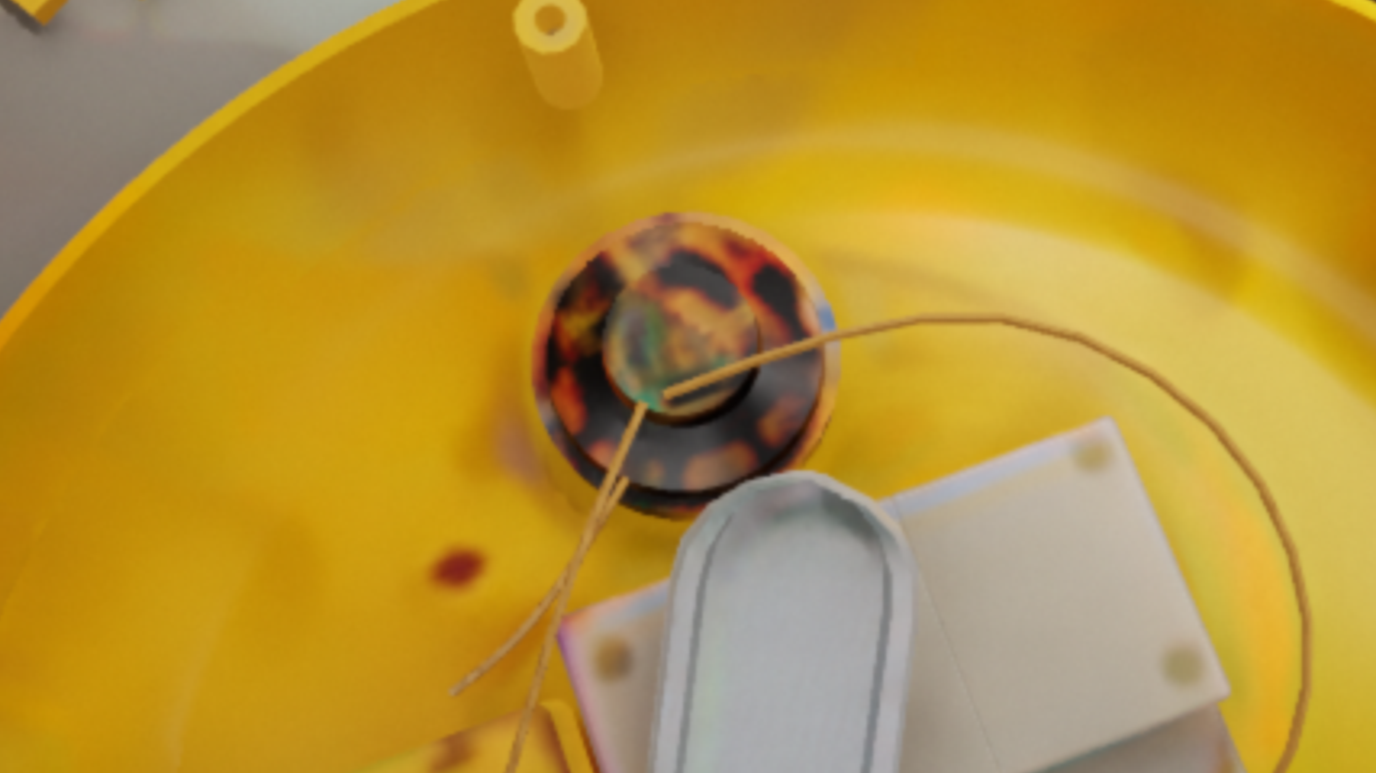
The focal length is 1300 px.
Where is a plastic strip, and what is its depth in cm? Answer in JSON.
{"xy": [758, 600], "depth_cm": 10.6}
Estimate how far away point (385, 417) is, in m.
0.139
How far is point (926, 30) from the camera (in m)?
0.136
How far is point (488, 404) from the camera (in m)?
0.139
